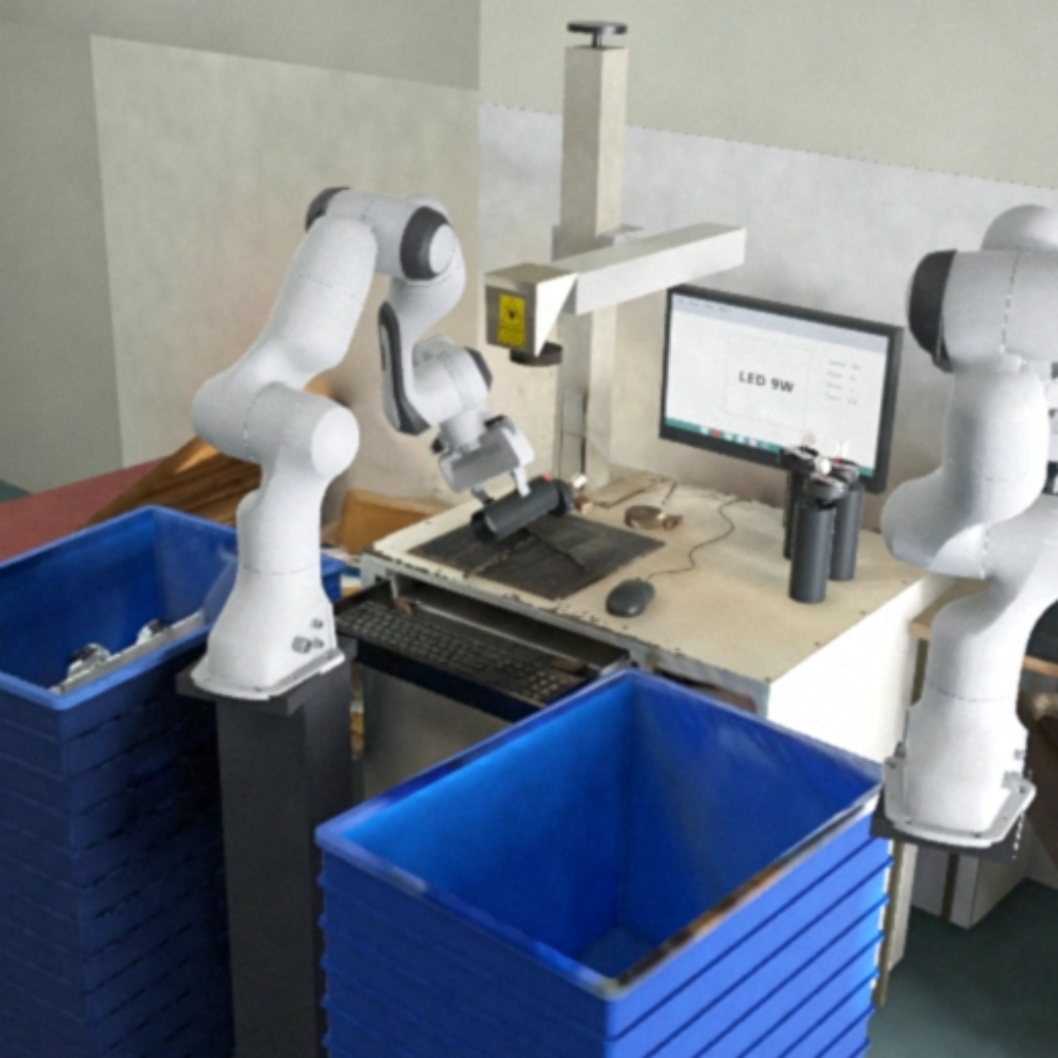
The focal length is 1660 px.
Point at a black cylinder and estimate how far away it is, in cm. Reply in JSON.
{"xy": [492, 516], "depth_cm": 274.5}
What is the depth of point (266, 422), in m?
2.160
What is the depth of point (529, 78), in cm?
333.3
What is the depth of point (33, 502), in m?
4.185
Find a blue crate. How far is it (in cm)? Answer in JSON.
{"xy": [551, 912], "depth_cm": 240.5}
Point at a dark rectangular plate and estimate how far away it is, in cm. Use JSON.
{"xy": [608, 553], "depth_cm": 276.2}
